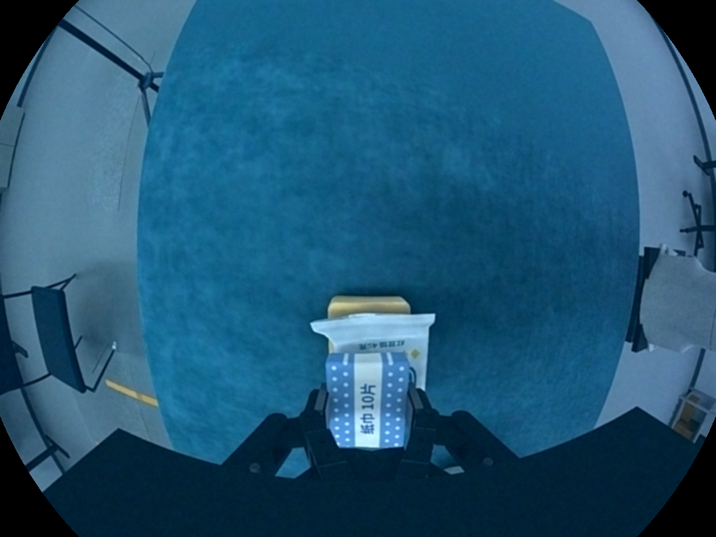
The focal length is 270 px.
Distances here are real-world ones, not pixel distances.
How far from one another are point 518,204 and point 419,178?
11.0cm

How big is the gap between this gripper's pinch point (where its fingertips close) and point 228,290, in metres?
0.167

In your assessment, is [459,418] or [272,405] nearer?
[459,418]

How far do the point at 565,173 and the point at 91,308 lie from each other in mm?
1984

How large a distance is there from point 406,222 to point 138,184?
4.440 feet

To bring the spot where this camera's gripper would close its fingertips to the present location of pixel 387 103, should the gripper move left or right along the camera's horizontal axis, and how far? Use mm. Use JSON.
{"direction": "right", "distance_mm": 22}

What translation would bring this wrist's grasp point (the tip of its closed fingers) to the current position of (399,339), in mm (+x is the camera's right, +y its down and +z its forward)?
(24, -38, 18)

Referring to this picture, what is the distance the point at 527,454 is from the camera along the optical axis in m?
0.268

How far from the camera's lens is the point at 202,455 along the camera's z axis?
0.265 meters

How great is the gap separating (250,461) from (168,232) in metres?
0.251

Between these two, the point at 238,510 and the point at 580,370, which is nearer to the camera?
the point at 238,510

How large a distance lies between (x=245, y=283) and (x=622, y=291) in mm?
488

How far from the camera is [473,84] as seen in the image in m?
0.225

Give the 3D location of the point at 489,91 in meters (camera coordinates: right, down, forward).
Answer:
(0.145, -0.197, 0.226)

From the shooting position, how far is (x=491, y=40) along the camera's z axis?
0.218 meters

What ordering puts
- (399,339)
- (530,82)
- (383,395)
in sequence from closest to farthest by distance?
(383,395) → (399,339) → (530,82)

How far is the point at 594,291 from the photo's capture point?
24.6cm

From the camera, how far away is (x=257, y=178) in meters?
0.234

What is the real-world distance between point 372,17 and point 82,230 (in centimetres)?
178.6

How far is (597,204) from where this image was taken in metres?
0.237

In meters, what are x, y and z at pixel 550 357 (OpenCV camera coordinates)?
(0.234, 0.108, 0.253)

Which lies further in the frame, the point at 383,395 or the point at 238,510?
the point at 383,395

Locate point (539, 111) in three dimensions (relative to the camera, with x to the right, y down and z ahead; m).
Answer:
(0.216, -0.186, 0.227)

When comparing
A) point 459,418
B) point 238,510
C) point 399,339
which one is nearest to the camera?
point 238,510

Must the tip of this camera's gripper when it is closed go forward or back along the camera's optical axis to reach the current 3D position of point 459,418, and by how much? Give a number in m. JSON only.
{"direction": "back", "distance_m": 0.050}

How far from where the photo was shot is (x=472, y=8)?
0.696 ft

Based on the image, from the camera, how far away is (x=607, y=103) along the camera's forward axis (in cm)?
22.2
